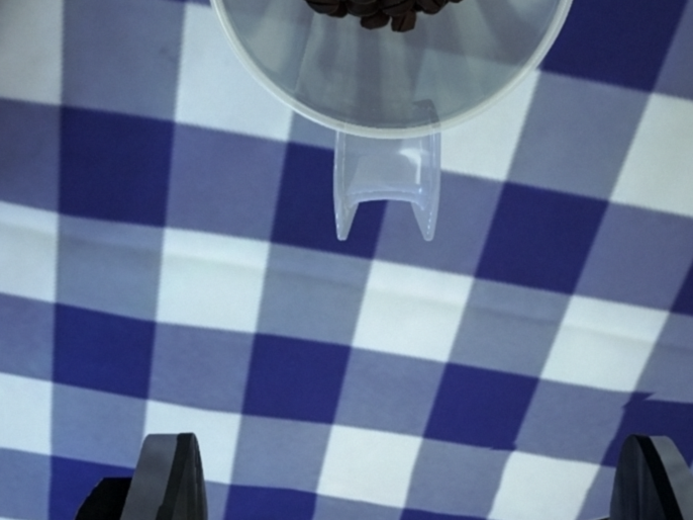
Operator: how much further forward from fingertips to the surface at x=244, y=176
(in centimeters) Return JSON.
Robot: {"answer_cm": 17.1}
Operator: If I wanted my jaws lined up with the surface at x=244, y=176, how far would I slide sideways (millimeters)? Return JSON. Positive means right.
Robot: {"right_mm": -49}
